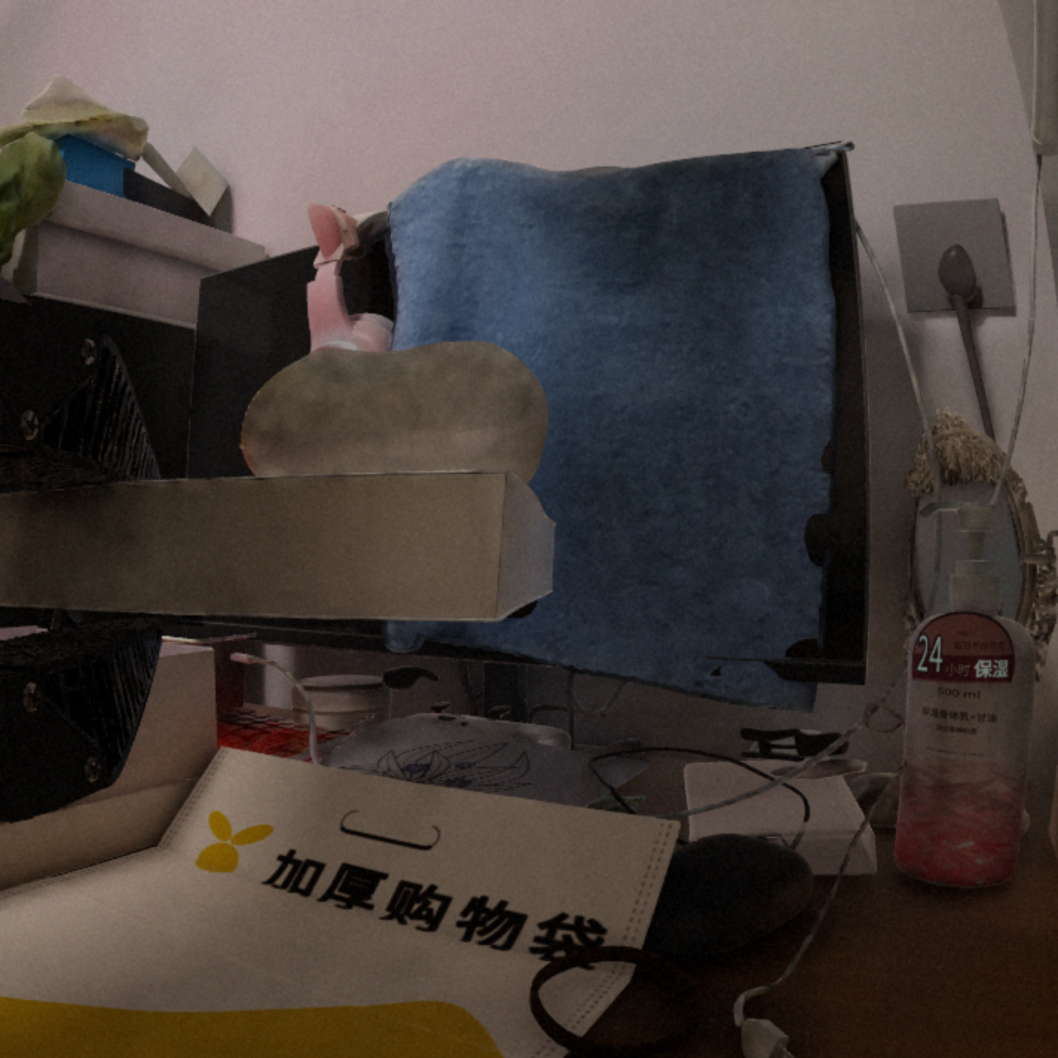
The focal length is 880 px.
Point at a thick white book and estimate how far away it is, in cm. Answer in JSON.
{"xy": [467, 569], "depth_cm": 14.7}
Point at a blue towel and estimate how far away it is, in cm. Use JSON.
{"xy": [681, 525], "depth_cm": 53.6}
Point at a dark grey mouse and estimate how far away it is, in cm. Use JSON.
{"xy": [725, 905], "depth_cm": 32.3}
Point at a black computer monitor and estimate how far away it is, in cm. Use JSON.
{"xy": [850, 663], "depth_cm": 48.1}
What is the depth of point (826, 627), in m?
0.492
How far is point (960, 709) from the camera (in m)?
0.359
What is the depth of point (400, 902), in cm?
37.3
